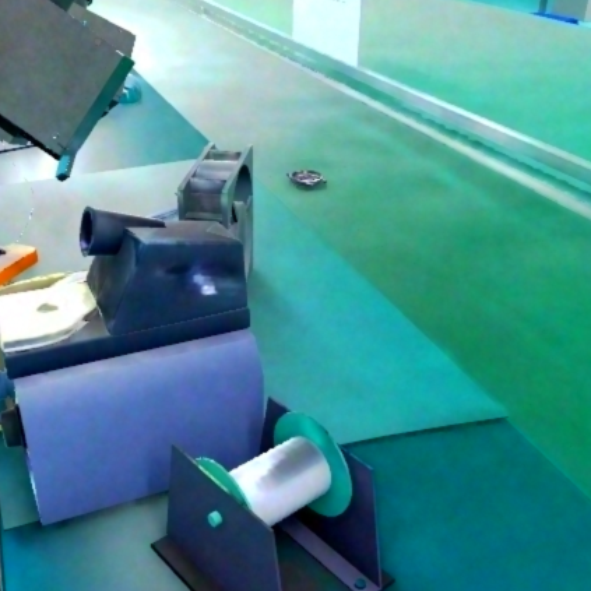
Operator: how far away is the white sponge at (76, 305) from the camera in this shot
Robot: 18.3 inches
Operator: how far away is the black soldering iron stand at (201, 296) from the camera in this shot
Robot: 18.1 inches
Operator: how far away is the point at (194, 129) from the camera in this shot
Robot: 47.7 inches
